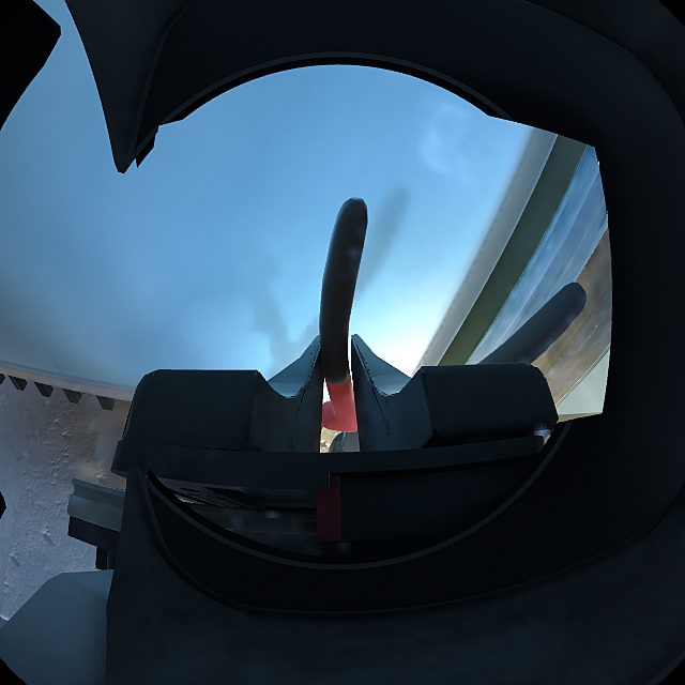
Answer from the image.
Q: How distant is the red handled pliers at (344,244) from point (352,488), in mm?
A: About 74mm apart.
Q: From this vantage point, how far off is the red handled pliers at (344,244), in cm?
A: 9.2cm, roughly.
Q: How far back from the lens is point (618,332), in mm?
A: I'd say 13mm.
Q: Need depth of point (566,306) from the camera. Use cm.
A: Approximately 11.1cm.
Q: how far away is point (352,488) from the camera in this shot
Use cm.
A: Looks like 3.4cm.
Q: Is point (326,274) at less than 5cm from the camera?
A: No.
